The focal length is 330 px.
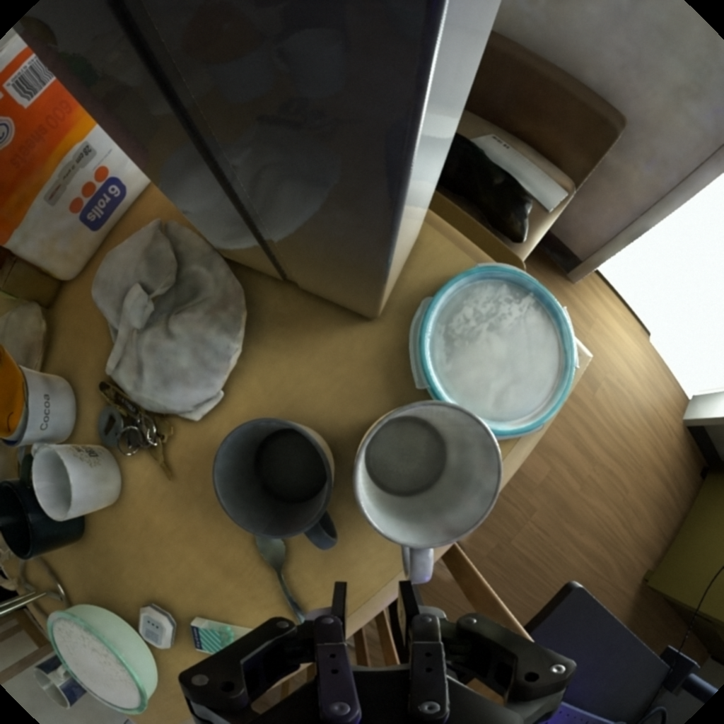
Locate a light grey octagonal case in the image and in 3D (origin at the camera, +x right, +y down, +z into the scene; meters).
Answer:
(149,622), at (-0.243, 0.297, 0.243)

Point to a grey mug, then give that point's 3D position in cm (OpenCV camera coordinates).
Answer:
[275,491], at (-8.1, 12.0, 28.9)

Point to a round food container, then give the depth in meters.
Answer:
(488, 333), 0.293 meters

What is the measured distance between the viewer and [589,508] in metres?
1.002

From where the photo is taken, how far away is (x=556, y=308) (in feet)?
0.943

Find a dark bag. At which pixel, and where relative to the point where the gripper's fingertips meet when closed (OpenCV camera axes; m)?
(503, 213), offset (0.287, -0.439, 0.447)

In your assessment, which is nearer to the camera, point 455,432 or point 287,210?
point 287,210

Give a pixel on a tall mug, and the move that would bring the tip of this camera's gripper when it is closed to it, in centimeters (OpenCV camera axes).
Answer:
[404, 476], offset (3.2, -2.6, 13.6)

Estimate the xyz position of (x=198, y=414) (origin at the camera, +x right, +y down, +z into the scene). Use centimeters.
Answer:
(-16.1, 5.2, 29.9)

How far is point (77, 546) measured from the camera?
275 millimetres

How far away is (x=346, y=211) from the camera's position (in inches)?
5.72

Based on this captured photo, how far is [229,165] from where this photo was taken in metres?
0.145

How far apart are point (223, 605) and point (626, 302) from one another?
171.6 centimetres

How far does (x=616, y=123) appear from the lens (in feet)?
1.576

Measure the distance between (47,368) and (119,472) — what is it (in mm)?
198

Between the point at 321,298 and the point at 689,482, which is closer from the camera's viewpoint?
the point at 321,298

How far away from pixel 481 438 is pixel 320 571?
0.212m

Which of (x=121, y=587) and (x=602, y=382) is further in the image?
(x=602, y=382)

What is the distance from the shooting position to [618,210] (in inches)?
29.53

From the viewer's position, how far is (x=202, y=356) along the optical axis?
0.895 feet

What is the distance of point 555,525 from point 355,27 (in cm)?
137.4

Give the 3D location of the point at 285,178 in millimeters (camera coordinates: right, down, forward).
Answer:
(-35, -85, 136)

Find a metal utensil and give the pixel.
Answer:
[265, 546]
